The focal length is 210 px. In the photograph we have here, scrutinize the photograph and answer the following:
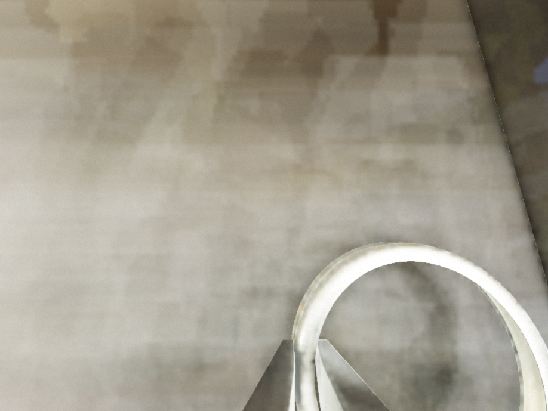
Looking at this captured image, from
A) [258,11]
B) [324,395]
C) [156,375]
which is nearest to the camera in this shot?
[324,395]

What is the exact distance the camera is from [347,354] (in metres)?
0.104

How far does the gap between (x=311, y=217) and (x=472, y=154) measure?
107 millimetres

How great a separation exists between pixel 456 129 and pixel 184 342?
20.0 centimetres

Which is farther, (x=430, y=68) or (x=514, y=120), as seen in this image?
(x=430, y=68)

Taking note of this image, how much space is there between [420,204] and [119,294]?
17.4 cm

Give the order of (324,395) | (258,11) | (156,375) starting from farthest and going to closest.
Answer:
(258,11) > (156,375) > (324,395)

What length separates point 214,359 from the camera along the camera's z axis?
0.355ft

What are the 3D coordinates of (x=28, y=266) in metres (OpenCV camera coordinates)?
(-0.135, 0.034, 0.128)

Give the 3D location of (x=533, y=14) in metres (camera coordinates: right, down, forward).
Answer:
(0.145, -0.106, 0.107)

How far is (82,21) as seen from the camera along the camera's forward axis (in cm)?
17.3

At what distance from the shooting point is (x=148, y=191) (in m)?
0.133

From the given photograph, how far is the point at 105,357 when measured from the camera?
4.45 inches

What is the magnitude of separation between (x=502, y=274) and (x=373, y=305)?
71mm

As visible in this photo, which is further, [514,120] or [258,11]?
[258,11]

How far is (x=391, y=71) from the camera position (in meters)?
0.141

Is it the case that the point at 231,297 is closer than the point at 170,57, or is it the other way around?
the point at 231,297

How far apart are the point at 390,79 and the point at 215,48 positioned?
12.8 centimetres

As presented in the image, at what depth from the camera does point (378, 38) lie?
149 mm

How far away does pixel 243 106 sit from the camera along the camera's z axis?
0.143 m

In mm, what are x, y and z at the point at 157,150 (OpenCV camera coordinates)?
(-73, -35, 140)

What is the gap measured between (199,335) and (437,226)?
0.462 ft

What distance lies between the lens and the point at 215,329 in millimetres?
112
